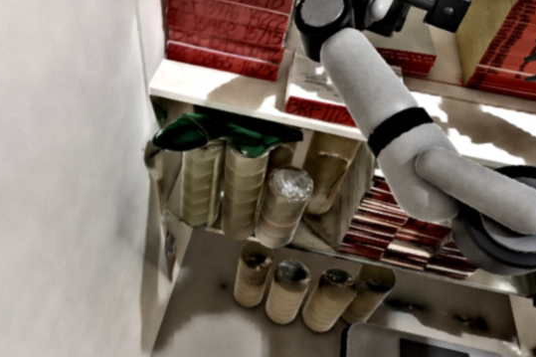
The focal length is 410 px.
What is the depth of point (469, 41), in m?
0.865
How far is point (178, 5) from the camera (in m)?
0.737
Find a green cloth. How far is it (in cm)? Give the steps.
Position in the image: (211, 122)
Endpoints: (163, 128), (303, 139)
Span in the image = sqrt((303 - 163)^2 + (139 - 128)^2) = 140 px
Actual span ≈ 27.5 cm
Distance = focal length * actual span / span in the image = 410 * 27.5 / 140 = 80.5 cm
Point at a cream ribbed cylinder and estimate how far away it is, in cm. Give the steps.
Position in the image: (289, 271)
Endpoints: (270, 287), (304, 296)
Span in the image = sqrt((304 - 270)^2 + (296 - 287)^2) = 35 px
Actual span ≈ 10.5 cm
Distance = focal length * actual span / span in the image = 410 * 10.5 / 35 = 123.0 cm
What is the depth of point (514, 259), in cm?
32.9
